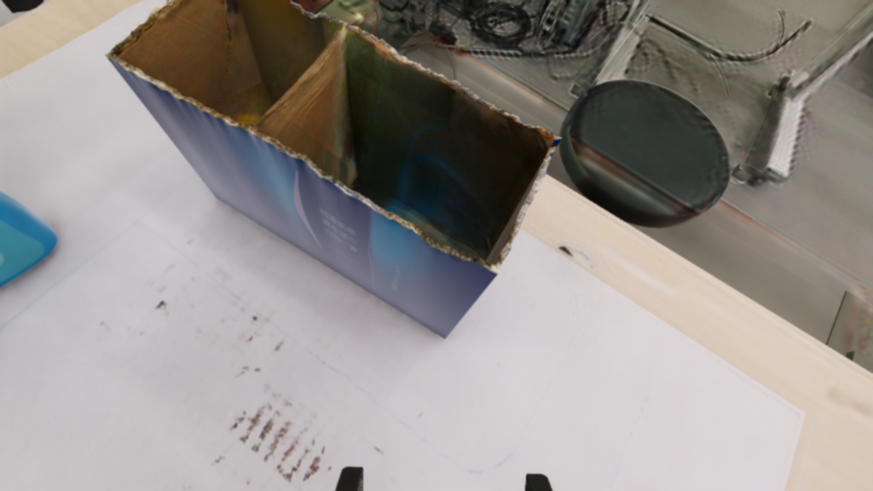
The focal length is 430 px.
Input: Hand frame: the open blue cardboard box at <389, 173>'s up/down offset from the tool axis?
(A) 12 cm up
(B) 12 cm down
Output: A
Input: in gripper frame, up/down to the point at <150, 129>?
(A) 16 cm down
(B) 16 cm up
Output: B
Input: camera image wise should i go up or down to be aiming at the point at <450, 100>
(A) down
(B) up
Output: B
